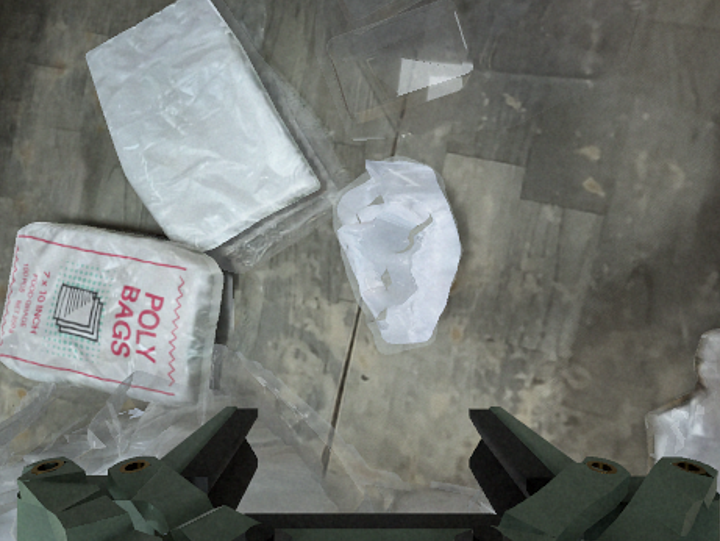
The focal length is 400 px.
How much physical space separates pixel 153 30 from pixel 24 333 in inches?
13.76

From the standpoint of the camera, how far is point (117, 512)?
0.239 ft

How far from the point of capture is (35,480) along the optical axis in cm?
8.4

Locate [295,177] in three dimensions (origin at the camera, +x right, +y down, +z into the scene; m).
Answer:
(-0.065, -0.094, 0.405)

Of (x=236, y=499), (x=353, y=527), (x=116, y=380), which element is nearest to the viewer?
(x=353, y=527)

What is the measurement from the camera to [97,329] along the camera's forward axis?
0.407 meters

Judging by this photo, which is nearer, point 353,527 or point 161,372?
point 353,527

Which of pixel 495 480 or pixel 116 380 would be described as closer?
pixel 495 480

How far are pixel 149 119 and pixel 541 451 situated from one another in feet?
1.498

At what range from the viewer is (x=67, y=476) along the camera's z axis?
0.087 meters

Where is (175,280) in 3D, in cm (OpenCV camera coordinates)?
(-18.2, 1.0, 39.6)

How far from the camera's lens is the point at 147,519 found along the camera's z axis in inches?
2.99

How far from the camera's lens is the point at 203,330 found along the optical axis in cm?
40.1

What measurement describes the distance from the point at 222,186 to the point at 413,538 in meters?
0.399

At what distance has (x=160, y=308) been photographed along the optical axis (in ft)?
1.300

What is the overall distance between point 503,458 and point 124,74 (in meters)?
0.491

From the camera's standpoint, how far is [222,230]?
41.5cm
